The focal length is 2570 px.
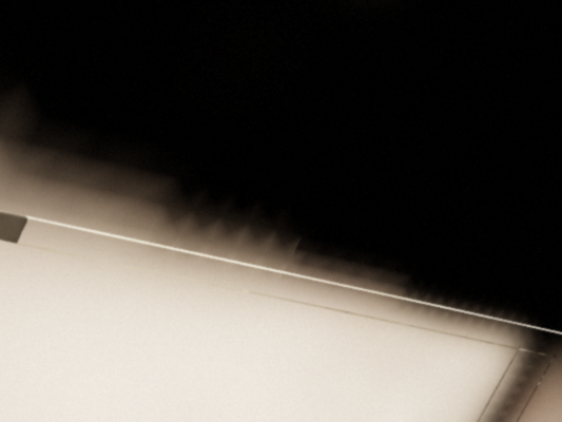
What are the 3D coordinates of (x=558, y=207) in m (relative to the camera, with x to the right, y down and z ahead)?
(0.431, -0.006, 3.991)

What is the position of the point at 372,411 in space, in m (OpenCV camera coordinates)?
(0.146, 0.319, 4.077)

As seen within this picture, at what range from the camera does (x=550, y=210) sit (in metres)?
3.989

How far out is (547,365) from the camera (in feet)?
13.664

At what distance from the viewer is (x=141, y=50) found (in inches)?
139.82

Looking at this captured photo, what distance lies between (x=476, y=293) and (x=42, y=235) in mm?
749

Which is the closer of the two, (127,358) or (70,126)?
(70,126)

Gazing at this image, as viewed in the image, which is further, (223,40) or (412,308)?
(412,308)

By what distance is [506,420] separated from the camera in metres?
4.197

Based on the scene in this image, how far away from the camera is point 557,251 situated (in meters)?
4.040

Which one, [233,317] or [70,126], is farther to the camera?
[233,317]

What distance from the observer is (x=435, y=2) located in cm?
369.5

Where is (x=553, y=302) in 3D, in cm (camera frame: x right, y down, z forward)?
(43.4, 14.6, 409.4)

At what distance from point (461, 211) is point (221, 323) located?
1.331ft

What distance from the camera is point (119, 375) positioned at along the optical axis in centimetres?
384.6

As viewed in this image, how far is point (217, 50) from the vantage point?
3598 mm

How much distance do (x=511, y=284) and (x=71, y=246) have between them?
75.7 centimetres

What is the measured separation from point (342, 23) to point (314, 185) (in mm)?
269

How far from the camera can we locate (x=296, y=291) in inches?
153.02

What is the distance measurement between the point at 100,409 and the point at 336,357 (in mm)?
385

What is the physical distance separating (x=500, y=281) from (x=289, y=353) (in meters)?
0.358
